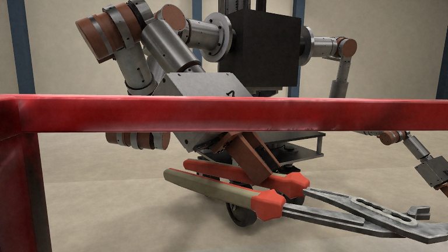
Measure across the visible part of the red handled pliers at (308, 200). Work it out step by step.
Physical span ~ 28.7 cm
Edge pixels: (166, 180), (429, 217)
Span in the image = sqrt((429 - 166)**2 + (217 - 180)**2) = 266 px
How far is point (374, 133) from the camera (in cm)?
110.5
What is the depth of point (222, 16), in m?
0.900
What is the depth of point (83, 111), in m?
0.178
